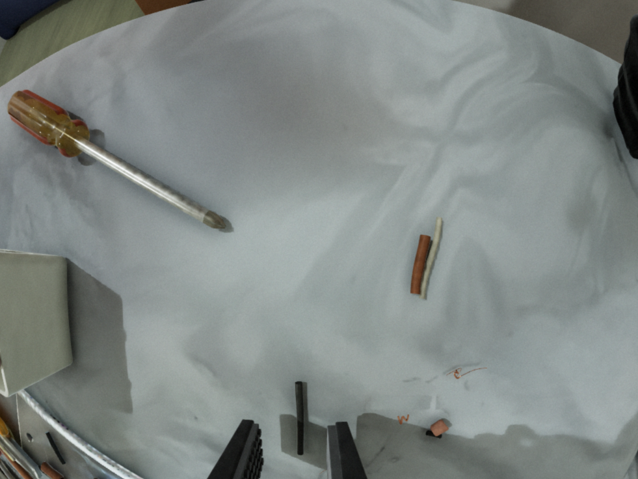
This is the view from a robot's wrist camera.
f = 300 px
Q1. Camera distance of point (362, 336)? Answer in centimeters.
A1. approx. 11.5 cm

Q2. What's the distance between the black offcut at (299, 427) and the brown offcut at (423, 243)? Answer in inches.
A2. approx. 3.6 in

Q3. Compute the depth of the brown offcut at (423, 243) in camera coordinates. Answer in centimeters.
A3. approx. 11.3 cm

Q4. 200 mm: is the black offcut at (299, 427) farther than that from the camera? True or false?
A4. false

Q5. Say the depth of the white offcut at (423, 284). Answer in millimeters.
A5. approx. 114 mm

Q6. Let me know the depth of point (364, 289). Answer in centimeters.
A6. approx. 11.6 cm

